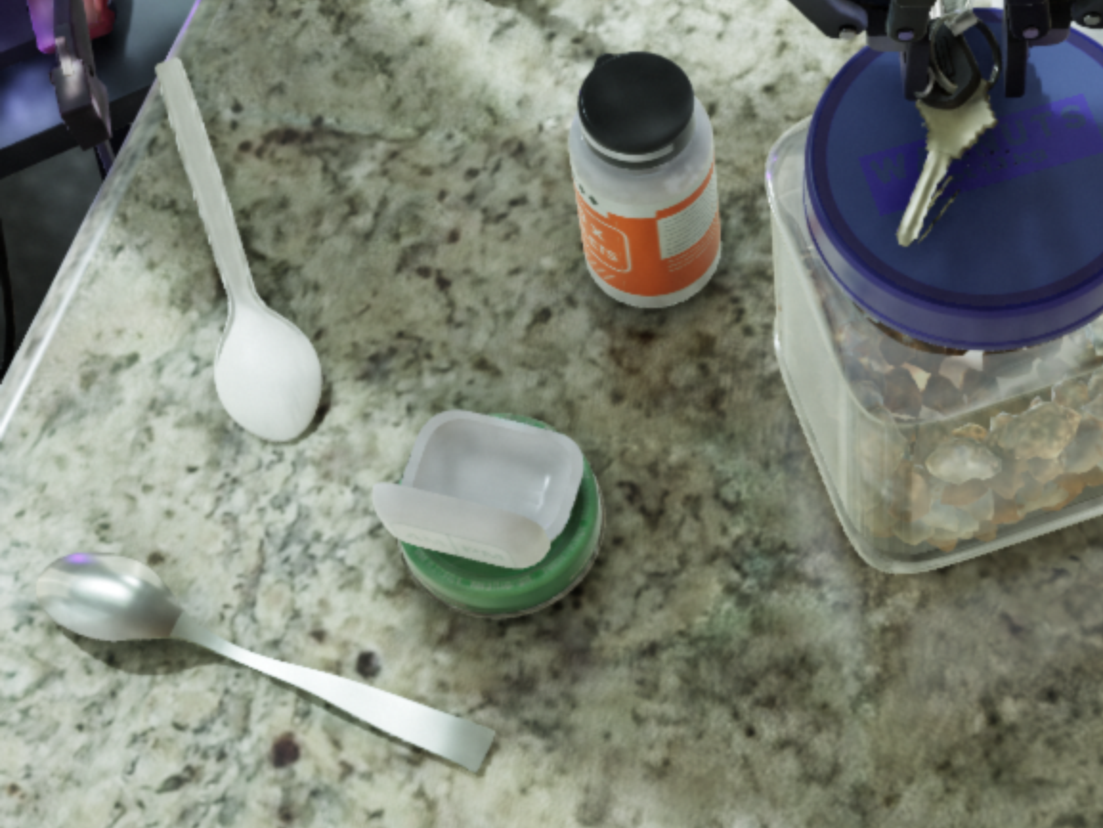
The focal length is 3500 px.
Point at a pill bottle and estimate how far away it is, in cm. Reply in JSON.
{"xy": [620, 209], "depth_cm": 121.0}
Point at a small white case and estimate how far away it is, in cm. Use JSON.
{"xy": [486, 513], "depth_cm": 115.9}
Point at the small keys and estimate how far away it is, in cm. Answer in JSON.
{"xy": [956, 67], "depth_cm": 107.8}
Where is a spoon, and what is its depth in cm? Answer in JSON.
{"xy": [264, 387], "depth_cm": 125.0}
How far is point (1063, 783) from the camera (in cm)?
118.3
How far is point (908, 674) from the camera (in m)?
1.203
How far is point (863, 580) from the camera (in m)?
1.220
